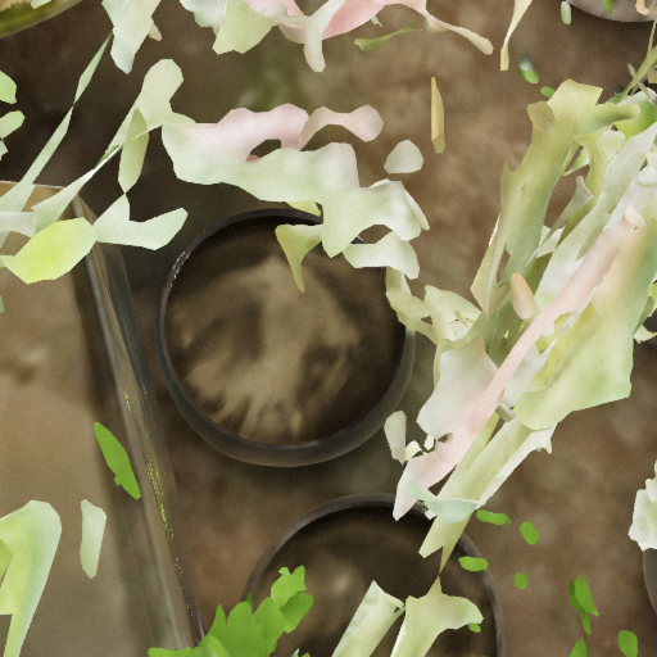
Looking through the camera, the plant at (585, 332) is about 398 mm away.
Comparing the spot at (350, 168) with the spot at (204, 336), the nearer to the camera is the spot at (350, 168).
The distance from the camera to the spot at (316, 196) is 401 mm.
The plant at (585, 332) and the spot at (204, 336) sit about 510 mm from each other.
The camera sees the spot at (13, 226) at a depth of 422 mm.
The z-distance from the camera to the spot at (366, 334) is 897 mm.
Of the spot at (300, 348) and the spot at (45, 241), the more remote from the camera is the spot at (300, 348).
